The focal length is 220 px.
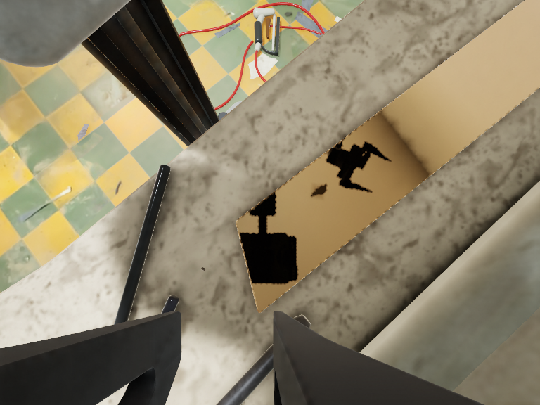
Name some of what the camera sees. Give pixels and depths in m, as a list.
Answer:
- slim black rod (253, 376): 0.139 m
- long brown strip (467, 98): 0.164 m
- black pencil (129, 303): 0.148 m

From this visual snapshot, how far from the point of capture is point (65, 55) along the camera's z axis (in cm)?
12.1

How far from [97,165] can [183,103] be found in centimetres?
93.0

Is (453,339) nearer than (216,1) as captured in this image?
Yes

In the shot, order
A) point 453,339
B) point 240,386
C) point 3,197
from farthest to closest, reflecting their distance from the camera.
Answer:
point 3,197 > point 240,386 > point 453,339

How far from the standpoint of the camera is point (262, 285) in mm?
150

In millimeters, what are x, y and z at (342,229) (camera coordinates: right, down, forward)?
(50, 19, 154)

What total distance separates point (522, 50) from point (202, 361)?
32.6 centimetres

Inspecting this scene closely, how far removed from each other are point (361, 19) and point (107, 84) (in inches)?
51.97

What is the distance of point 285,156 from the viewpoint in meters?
0.17

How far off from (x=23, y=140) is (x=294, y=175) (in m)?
1.50

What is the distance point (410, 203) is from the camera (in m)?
0.16

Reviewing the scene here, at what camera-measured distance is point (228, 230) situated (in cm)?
15.9

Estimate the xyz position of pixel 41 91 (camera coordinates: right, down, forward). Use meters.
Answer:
(-1.109, -0.538, 1.078)

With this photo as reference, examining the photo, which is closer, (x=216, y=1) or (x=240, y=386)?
(x=240, y=386)

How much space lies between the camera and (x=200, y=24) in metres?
1.11

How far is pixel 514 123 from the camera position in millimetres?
168

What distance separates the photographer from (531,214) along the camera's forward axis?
132 millimetres
